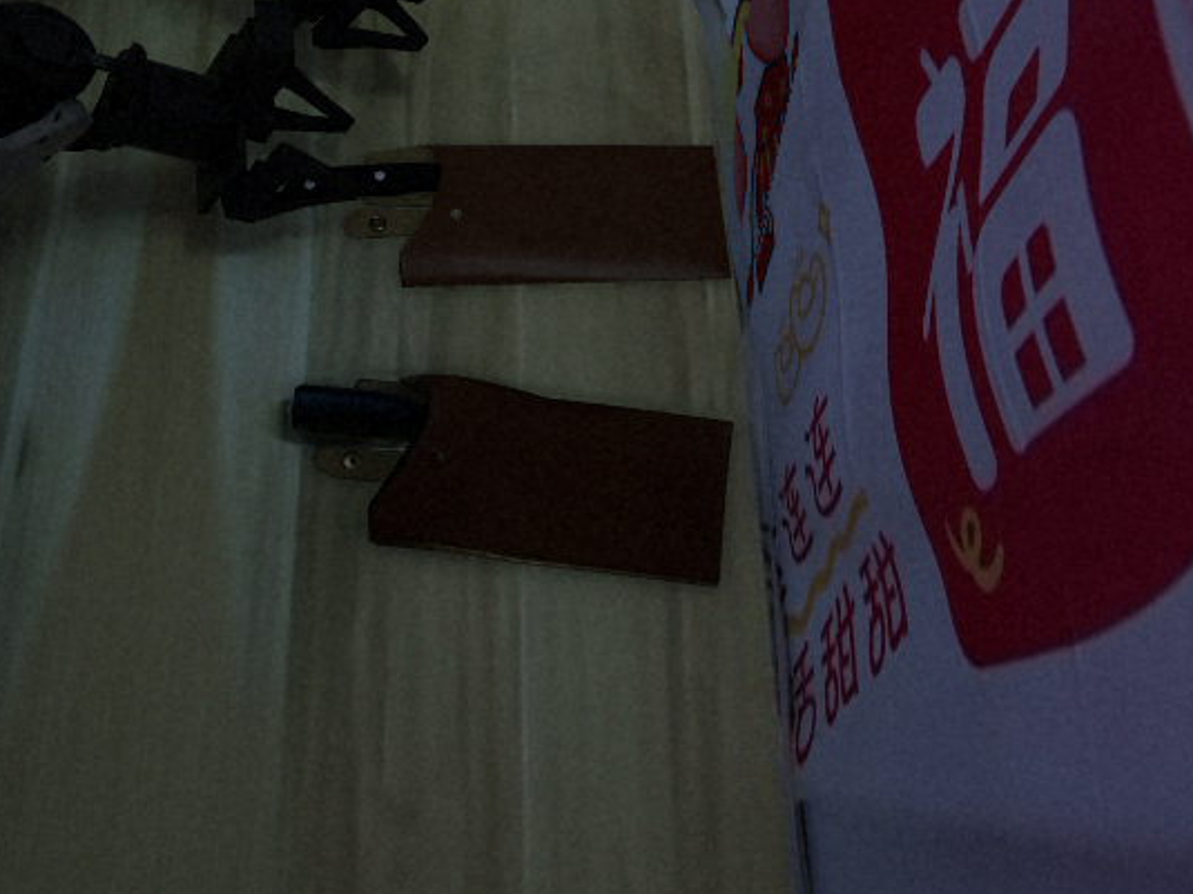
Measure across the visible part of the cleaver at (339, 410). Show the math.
Actual size ~ 8.2 cm
Edge pixels: (290, 407), (420, 417)
Size in pixels = sqrt((420 - 290)**2 + (417 - 407)**2) = 130 px
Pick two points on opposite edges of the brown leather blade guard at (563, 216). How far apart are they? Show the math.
Actual size ~ 26.7 cm
Edge pixels: (346, 216), (721, 216)
Size in pixels = 721 - 346 = 375 px
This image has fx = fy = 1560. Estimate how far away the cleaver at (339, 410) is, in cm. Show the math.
Depth = focal length * actual size / size in pixels = 1560 * 8.2 / 130 = 98.4 cm
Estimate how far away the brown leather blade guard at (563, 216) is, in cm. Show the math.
Depth = focal length * actual size / size in pixels = 1560 * 26.7 / 375 = 111.1 cm
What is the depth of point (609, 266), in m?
1.089
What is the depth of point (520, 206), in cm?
110.0
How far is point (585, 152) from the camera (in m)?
1.136
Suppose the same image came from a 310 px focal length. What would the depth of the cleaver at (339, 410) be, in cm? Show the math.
Depth = focal length * actual size / size in pixels = 310 * 8.2 / 130 = 19.6 cm
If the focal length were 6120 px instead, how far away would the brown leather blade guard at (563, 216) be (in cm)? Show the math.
Depth = focal length * actual size / size in pixels = 6120 * 26.7 / 375 = 435.7 cm
